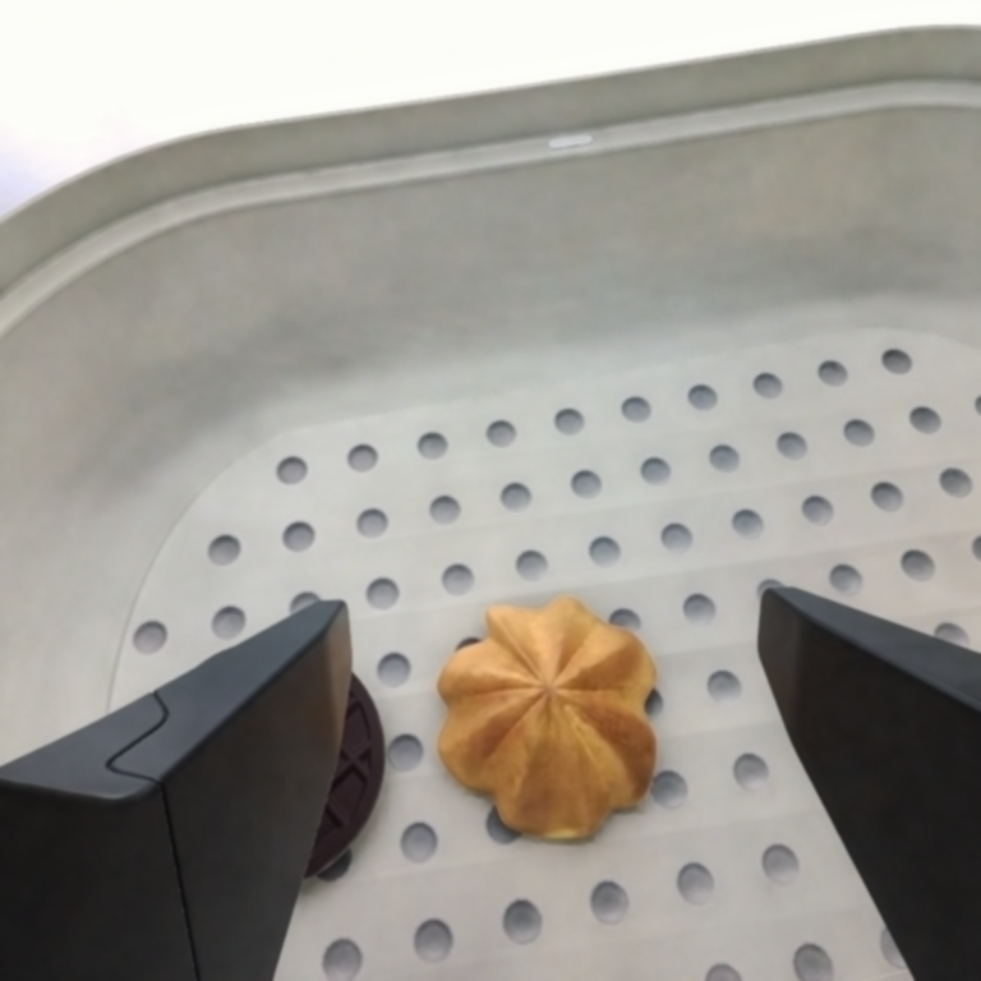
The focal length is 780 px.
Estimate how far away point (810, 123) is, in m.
0.168
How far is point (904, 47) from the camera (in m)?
0.164
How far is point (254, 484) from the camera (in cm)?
17.4
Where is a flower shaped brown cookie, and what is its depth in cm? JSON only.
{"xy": [577, 750], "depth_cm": 13.8}
